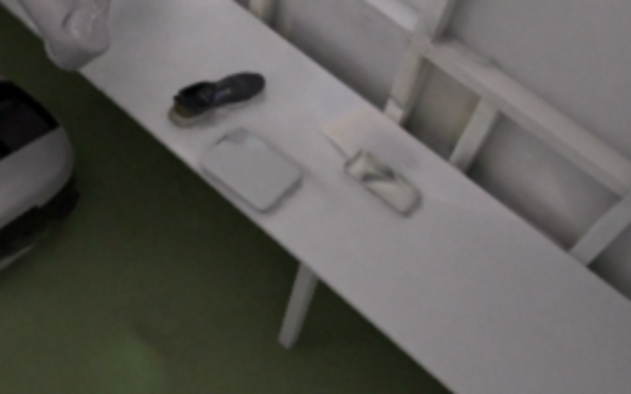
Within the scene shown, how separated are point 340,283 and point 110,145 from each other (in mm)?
1337

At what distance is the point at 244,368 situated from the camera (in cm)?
234.1

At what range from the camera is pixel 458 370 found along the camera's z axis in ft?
5.412

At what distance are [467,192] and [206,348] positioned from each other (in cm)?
100.4

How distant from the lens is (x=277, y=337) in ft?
7.905

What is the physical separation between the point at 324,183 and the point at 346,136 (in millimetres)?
169

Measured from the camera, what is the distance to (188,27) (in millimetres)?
2072

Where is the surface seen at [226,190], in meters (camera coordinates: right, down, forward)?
(-0.220, -0.019, 1.807)

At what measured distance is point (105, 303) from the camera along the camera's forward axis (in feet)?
7.829

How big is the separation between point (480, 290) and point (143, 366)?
1.117m

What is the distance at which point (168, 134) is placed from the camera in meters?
1.869

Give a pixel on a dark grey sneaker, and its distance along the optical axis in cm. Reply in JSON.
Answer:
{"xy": [208, 99], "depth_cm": 186.9}

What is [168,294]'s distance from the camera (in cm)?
243.2

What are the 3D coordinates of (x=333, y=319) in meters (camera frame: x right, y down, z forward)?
(0.064, 0.411, 2.469)

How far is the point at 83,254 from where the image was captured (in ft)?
8.078

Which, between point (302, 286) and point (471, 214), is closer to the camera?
point (471, 214)
